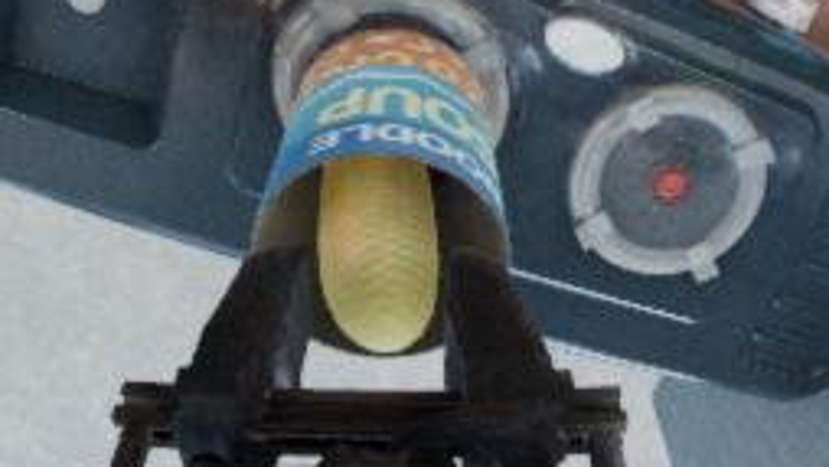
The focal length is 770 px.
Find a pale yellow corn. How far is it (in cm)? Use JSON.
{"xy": [403, 240], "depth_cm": 19.2}
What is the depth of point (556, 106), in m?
0.256
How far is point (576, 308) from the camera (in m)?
0.310
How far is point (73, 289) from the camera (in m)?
1.185
